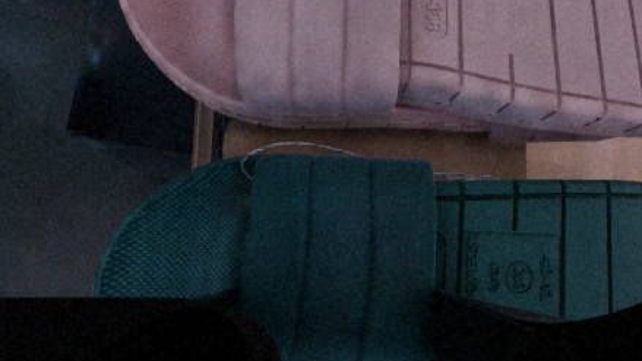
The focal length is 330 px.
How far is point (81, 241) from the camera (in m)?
1.016
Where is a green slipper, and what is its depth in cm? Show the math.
Pixel: (334, 225)
Opposite edges: (129, 212), (432, 299)
Size in pixels = √((432 - 129)² + (299 - 212)²) = 315 px
Actual size ≈ 12.9 cm
Depth = focal length × actual size / size in pixels = 330 × 12.9 / 315 = 13.5 cm
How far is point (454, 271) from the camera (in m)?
0.139
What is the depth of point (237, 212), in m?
0.161
